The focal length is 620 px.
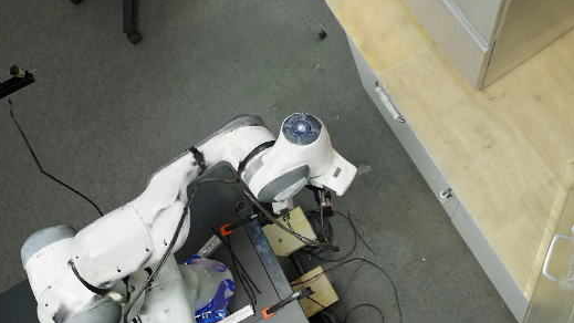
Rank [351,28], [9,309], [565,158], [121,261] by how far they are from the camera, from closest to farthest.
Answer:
1. [121,261]
2. [565,158]
3. [351,28]
4. [9,309]

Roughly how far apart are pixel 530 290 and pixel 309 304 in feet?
3.323

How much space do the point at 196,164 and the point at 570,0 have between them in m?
0.819

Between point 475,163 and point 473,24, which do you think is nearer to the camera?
point 473,24

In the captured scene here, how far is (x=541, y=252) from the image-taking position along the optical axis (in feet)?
4.628

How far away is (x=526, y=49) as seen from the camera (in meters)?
1.399

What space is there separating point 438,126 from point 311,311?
101.6cm

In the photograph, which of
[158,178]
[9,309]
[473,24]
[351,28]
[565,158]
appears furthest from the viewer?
[9,309]

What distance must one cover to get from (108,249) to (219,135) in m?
0.297

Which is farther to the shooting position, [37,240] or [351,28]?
[351,28]

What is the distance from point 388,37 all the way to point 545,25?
40.3 cm

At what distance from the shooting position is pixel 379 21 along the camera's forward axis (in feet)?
5.244

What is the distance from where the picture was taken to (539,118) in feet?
4.811

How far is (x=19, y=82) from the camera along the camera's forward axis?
128.4cm

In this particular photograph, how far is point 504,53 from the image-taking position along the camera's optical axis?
51.74 inches

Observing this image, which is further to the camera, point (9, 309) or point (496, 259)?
point (9, 309)

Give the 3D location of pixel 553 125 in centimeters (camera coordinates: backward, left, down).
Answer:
(-145.6, -63.3, -8.5)

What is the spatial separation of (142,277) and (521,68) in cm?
100.5

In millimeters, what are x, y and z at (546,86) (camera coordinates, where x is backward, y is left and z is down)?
(-1476, -626, -180)

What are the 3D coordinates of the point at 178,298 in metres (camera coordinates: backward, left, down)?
(-1.328, 0.228, 0.288)

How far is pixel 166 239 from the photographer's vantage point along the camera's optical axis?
1016 mm

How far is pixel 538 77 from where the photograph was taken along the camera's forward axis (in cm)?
148.5

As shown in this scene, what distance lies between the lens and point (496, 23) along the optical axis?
1085 mm
